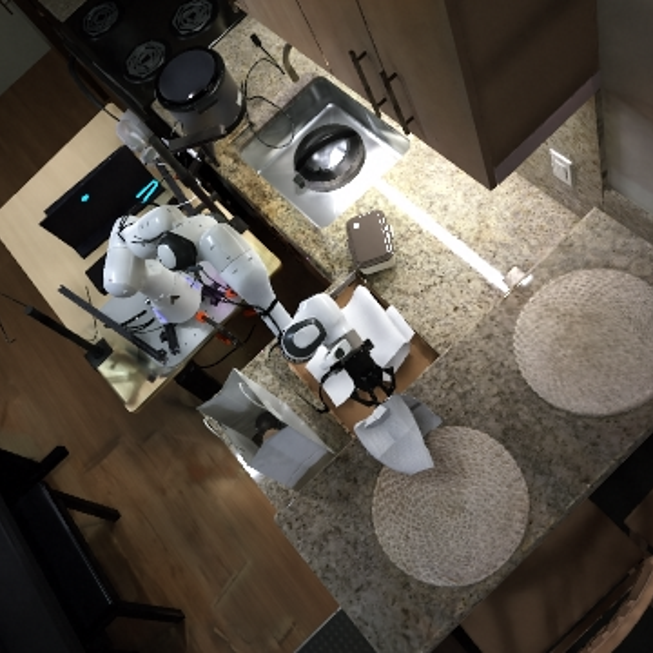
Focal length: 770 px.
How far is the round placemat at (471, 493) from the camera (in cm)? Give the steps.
Real size ≈ 37.9 cm
Opposite edges: (390, 556), (516, 460)
Size in the image = √((516 − 390)² + (556 − 460)²) = 158 px
Depth = focal length × real size / size in the image = 770 × 37.9 / 158 = 184.7 cm
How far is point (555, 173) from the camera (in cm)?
205.0
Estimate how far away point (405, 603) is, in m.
1.80
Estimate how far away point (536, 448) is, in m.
1.84
